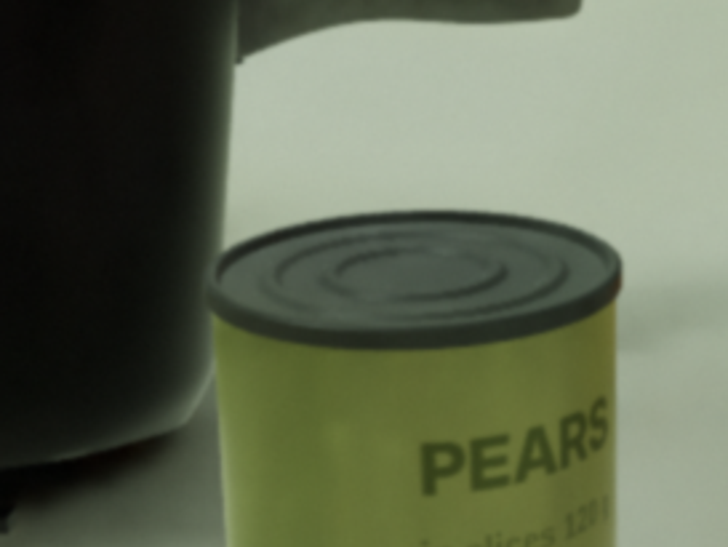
the point at (169, 206) z distance from camera	32.0 centimeters
farther one between the point at (598, 260) and the point at (654, 57)	the point at (654, 57)
the point at (145, 228) camera depth	31.5 centimeters
3D dist the point at (598, 260) to the point at (281, 310)	3.6 centimeters
the point at (281, 310) depth estimate	21.8 centimeters
